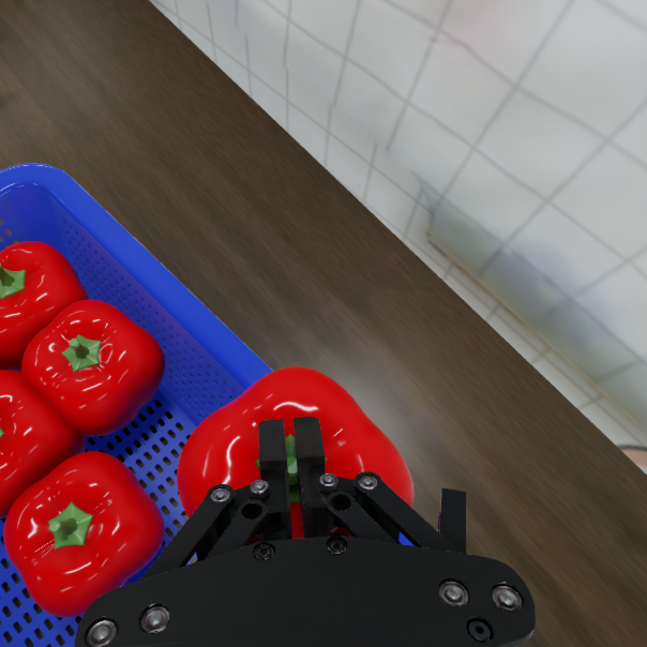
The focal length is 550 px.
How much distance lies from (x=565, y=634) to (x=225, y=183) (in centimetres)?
42.5

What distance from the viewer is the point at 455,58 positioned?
38.9 cm

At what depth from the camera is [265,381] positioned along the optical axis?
0.635 ft

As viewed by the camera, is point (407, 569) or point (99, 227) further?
point (99, 227)

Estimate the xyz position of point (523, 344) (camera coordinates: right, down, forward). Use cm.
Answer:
(19.6, 2.0, 55.2)

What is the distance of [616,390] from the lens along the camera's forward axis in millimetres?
493

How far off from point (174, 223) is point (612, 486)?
1.302ft

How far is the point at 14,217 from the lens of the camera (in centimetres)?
35.7

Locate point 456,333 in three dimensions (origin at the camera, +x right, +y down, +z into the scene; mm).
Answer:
(106, 8, 444)

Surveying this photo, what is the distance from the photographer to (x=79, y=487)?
0.285m

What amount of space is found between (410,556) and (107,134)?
0.500m

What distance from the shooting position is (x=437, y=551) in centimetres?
12.2

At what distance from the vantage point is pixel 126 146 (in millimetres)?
499

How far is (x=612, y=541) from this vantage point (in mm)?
389

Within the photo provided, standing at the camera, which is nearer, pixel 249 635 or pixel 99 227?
pixel 249 635

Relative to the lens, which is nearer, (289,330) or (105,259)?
(105,259)

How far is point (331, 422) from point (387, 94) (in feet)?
1.186
